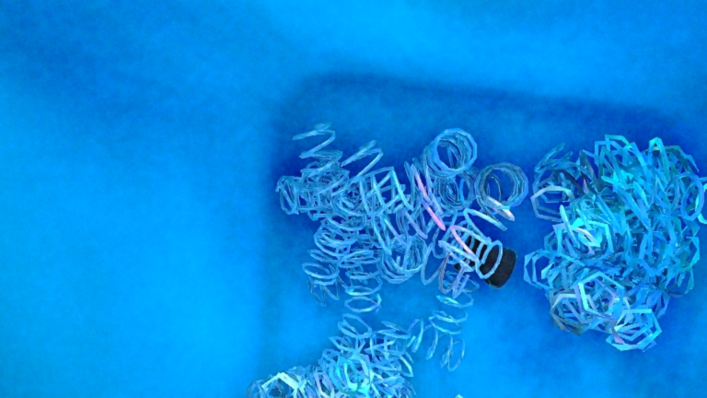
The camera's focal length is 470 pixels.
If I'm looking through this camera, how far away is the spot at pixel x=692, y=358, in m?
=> 0.083 m
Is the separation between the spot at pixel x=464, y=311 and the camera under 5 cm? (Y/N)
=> N
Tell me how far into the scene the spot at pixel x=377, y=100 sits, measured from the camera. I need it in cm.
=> 9.1 cm
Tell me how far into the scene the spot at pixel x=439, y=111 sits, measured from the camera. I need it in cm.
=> 9.0 cm
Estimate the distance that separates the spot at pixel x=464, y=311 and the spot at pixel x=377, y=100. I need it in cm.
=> 4.5 cm
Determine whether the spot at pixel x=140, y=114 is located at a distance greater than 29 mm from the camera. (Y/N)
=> Y
